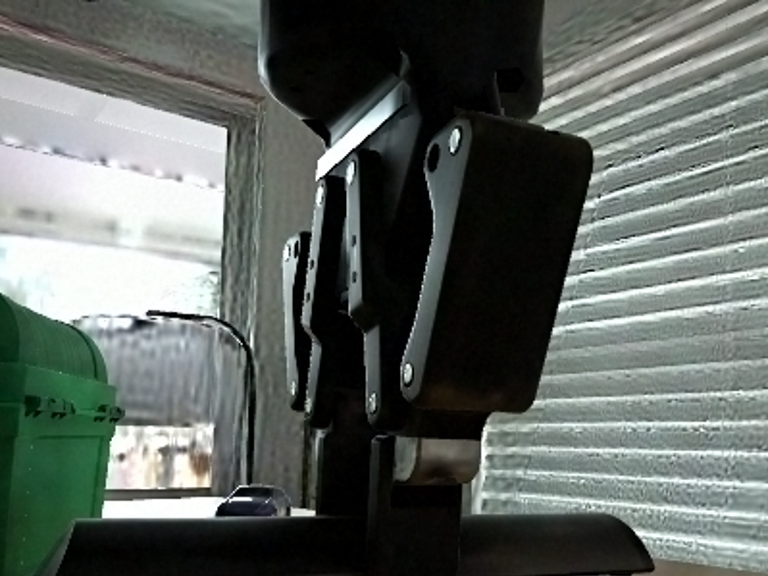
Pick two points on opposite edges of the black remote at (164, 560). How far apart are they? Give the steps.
Real size ≈ 6.7 cm
Opposite edges: (42, 562), (365, 558)
Size in the image = √((365 - 42)² + (562 - 558)²) = 323 px
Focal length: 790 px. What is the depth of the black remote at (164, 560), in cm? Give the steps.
Depth = focal length · real size / size in the image = 790 · 6.7 / 323 = 16.4 cm
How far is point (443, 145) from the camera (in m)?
0.155
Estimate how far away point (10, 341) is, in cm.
25.6
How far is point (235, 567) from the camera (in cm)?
17.0
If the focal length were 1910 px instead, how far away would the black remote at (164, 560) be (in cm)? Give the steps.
Depth = focal length · real size / size in the image = 1910 · 6.7 / 323 = 39.6 cm
